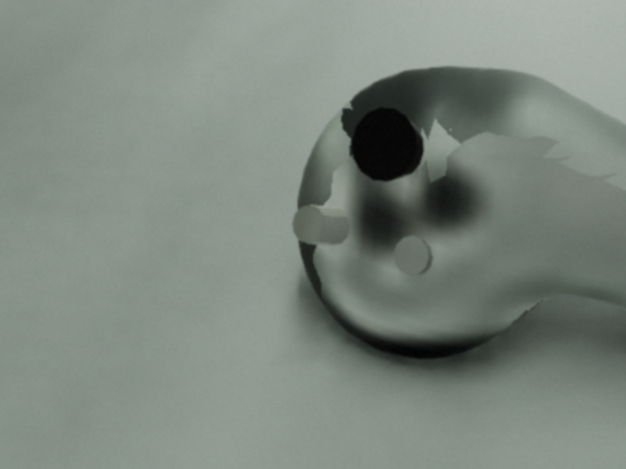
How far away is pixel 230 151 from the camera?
0.425 meters

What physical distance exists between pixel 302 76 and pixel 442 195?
13.1 centimetres

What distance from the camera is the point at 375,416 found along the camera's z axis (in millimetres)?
340

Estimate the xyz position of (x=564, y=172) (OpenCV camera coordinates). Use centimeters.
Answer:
(4.8, -1.2, 32.5)

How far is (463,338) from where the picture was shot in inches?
13.53

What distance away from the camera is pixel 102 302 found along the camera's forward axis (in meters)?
0.373

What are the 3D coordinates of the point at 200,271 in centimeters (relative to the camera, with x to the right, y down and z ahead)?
(-2.5, 0.8, 38.2)

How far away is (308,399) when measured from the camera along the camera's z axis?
1.132 feet

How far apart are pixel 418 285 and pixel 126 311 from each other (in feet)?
0.224

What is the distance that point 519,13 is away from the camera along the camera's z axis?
488 mm

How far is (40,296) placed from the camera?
37.5 centimetres

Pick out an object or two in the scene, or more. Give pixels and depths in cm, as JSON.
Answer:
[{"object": "controller", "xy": [433, 249], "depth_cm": 33.8}]

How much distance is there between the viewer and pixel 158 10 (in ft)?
1.608

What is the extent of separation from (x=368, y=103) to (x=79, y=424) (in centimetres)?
8.8

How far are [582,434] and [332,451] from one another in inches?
1.97
